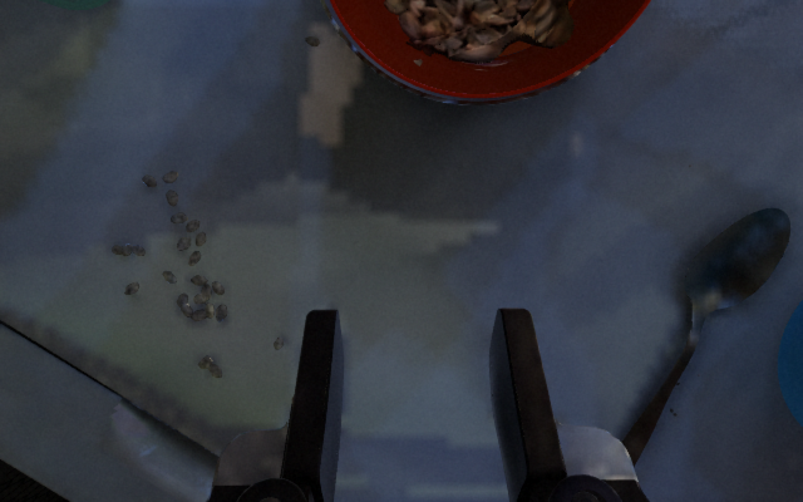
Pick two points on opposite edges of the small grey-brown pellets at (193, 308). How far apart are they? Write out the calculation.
Real size ~ 2.0 cm
Endpoints: (177, 302), (213, 316)
Apparent size = sqrt((213 - 177)**2 + (316 - 302)**2) = 39 px
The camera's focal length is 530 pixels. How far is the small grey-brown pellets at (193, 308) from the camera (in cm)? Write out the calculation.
Depth = focal length * real size / apparent size = 530 * 2.0 / 39 = 27.2 cm
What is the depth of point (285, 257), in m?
0.27
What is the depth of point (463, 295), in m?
0.26
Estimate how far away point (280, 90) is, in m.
0.25
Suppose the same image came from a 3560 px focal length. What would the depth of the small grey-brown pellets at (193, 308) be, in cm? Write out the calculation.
Depth = focal length * real size / apparent size = 3560 * 2.0 / 39 = 182.6 cm
